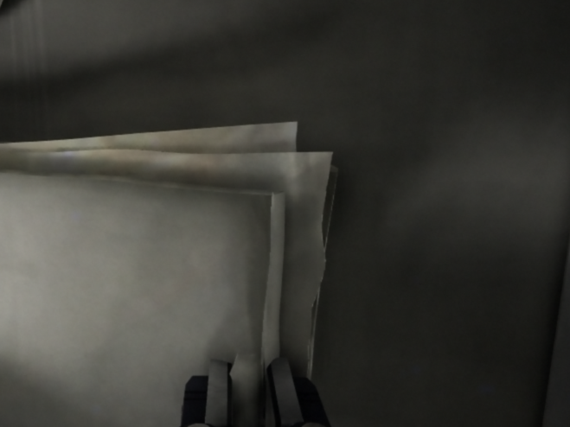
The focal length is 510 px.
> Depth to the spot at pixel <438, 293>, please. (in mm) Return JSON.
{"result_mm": 205}
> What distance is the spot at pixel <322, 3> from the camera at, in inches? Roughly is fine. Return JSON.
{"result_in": 8}
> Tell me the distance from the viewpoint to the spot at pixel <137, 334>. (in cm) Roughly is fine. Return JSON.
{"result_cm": 15}
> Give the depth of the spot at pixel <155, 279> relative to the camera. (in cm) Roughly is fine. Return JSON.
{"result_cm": 15}
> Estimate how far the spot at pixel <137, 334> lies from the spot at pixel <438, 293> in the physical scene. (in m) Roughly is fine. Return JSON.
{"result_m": 0.12}
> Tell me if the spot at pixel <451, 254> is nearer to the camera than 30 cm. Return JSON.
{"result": true}
